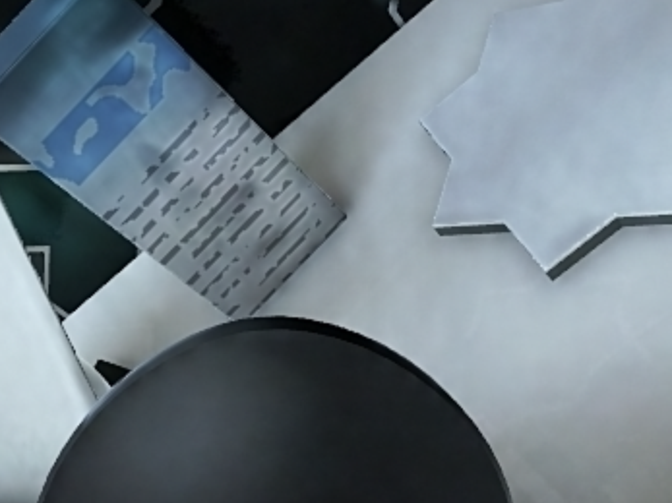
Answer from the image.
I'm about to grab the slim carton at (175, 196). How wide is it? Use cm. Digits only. 6.6
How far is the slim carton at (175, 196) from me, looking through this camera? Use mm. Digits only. 445
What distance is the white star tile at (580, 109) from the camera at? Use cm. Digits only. 43.7
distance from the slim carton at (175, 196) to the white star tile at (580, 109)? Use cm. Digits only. 15.8
